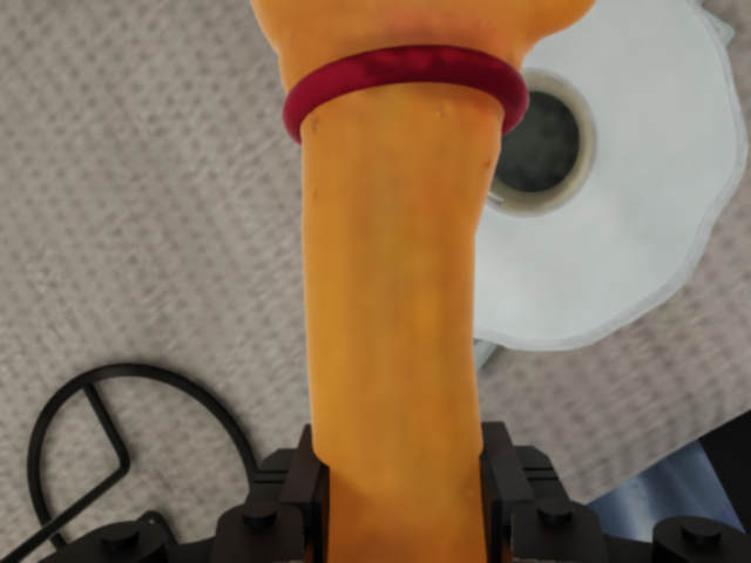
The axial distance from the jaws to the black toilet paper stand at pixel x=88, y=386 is 24.0 centimeters.
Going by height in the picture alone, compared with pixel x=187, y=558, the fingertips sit higher.
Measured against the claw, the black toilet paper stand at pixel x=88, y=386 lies left.
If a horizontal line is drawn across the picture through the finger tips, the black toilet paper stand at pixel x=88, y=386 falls above it.
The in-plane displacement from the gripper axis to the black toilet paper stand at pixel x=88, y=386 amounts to 15.7 centimeters to the left and 5.9 centimeters down.
